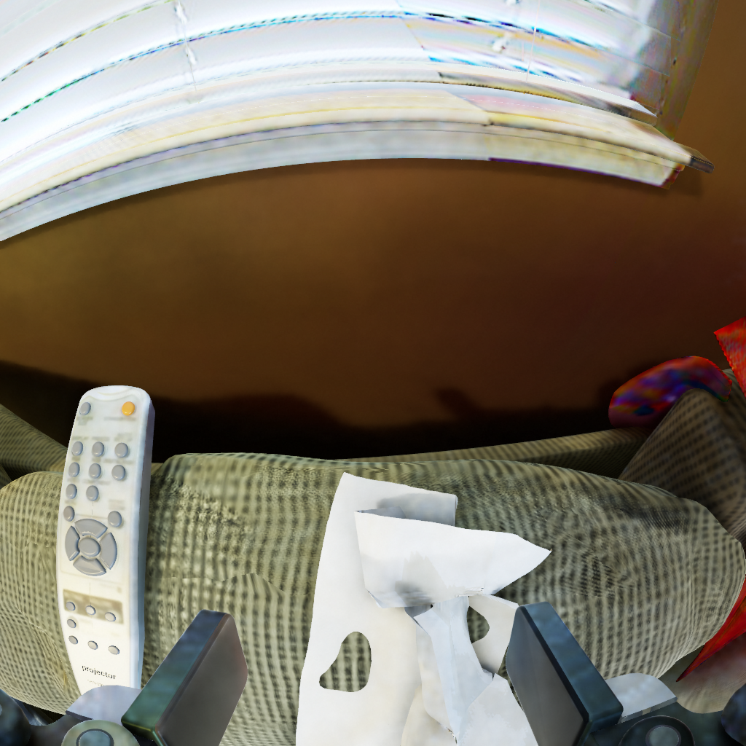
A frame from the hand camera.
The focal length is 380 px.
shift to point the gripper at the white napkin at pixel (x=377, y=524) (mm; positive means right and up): [+0, +19]
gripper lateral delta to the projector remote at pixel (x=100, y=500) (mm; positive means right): -123
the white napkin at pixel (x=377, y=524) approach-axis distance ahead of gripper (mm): 28
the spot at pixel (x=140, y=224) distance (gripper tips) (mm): 438
